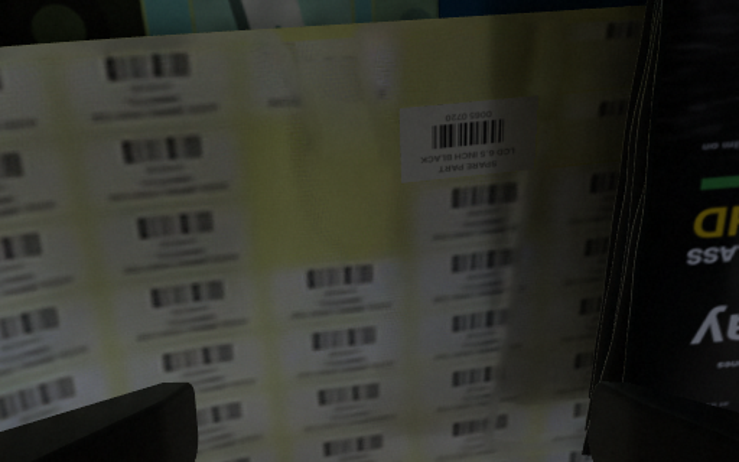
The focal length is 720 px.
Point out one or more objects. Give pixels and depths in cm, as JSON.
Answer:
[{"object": "white barcode label", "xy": [451, 155], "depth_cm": 19.9}]

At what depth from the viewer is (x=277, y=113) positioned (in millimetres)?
185

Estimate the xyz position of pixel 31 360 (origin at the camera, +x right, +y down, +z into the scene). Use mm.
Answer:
(-93, 35, 197)

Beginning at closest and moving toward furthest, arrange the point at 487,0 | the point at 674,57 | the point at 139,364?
1. the point at 674,57
2. the point at 487,0
3. the point at 139,364

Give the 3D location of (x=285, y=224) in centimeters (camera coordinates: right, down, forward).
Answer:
(-2.3, -0.2, 19.9)

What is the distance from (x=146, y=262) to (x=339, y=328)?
0.059m

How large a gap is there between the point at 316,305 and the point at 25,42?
0.335 feet

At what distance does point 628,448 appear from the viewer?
0.085m

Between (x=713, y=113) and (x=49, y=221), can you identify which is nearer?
(x=713, y=113)

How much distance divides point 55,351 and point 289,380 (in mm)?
67

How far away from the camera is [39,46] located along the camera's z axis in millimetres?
168

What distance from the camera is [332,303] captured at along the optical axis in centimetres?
21.2

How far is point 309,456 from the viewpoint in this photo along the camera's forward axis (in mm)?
235

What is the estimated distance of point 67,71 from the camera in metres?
0.172

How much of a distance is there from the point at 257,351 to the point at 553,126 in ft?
0.353

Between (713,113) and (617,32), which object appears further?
(617,32)

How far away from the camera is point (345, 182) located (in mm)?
197

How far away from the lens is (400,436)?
0.238 meters
